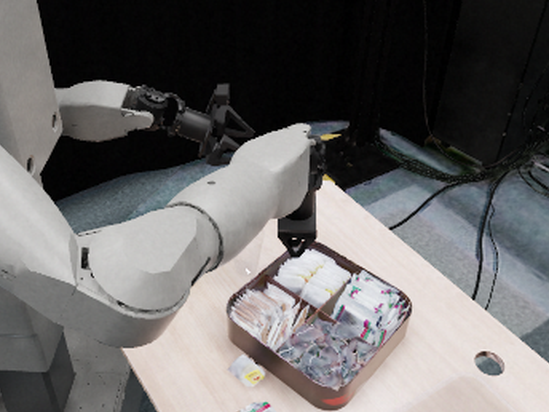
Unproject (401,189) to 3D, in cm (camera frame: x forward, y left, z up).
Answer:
(244.2, -48.8, 6.6)

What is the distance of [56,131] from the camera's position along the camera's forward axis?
3.387 ft

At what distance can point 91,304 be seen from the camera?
59.2cm

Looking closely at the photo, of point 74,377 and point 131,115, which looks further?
point 74,377

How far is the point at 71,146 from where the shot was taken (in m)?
2.216

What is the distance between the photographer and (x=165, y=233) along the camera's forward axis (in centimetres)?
64.7

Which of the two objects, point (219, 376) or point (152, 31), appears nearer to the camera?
point (219, 376)

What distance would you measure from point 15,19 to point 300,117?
1.963 m

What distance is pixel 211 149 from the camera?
123.4cm

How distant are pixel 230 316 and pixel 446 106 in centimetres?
169.3

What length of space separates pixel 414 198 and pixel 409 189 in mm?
57

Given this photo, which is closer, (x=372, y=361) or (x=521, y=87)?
(x=372, y=361)

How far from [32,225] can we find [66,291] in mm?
69

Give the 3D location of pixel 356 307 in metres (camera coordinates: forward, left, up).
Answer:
(1.105, -0.142, -0.175)

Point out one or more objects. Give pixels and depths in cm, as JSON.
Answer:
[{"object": "mesh tea bag", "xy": [305, 332], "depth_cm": 105.7}, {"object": "brown tea box", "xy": [275, 368], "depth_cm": 105.1}]

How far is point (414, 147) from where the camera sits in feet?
8.712

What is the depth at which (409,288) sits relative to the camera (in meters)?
1.230

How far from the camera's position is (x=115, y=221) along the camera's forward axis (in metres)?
2.244
